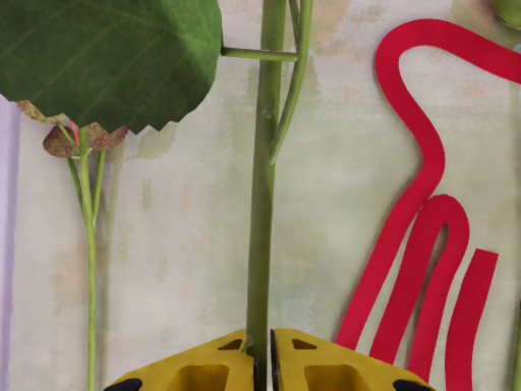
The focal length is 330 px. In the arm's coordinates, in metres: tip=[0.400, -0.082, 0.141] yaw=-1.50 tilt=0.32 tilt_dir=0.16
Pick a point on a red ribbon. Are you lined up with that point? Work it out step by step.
Red ribbon: at (466, 41)
Going straight down, the gripper lands at: (274, 268)
Gap right in the image: about 0.094 m
Gap up in the image: about 0.111 m
Image right, in the arm's axes = (cos(yaw), sin(yaw)) = (cos(-1.50), sin(-1.50)) = (0.071, -0.997)
Image up, in the arm's axes = (-sin(yaw), cos(yaw)) = (0.997, 0.071)
Move = gap right * image right + gap up * image up = 0.094 * (0.071, -0.997) + 0.111 * (0.997, 0.071) = (0.117, -0.086) m
Goal = tip + move = (0.400, -0.082) + (0.117, -0.086) = (0.517, -0.168) m
Distance to move = sqrt(0.117^2 + (-0.086)^2) = 0.145 m
Lined up (within 0.02 m)? 0.145 >= 0.02, so no
